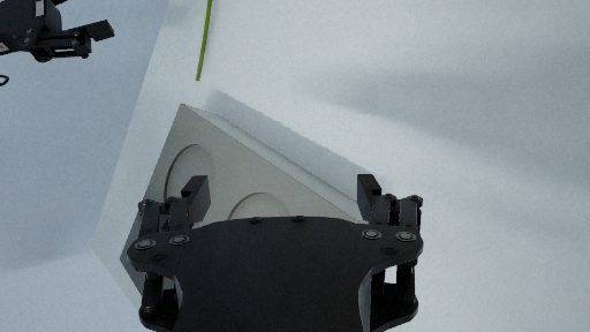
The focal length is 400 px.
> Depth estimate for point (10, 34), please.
about 36.3 centimetres
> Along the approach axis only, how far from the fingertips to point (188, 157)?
about 17.7 centimetres
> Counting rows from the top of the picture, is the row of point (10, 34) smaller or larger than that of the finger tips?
smaller
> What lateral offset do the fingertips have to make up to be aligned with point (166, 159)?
left 12.2 centimetres
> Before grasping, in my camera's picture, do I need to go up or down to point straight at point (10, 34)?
up
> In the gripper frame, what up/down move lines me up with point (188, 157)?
down 4.1 centimetres
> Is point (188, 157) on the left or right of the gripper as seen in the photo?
left
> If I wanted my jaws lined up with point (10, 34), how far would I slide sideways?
left 25.5 centimetres
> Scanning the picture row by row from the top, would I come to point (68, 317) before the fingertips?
no
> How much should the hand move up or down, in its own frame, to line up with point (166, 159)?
down 5.0 centimetres
